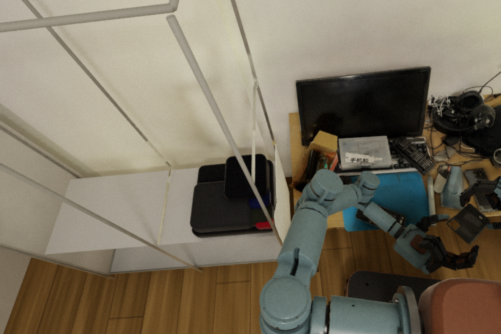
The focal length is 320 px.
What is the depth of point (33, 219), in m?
1.352
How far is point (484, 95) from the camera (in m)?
1.373
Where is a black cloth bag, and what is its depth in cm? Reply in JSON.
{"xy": [482, 142], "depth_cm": 118.2}
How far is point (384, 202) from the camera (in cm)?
116.2
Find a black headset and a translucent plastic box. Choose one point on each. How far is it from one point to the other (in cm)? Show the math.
Black headset: at (485, 114), depth ~ 118.5 cm
Translucent plastic box: at (370, 143), depth ~ 122.5 cm
Difference in the image plane ~ 42.8 cm
Depth difference = 122.5 - 118.5 = 4.0 cm
Distance = sqrt(difference in the image plane**2 + depth difference**2) = sqrt(42.8**2 + 4.0**2) = 43.0 cm
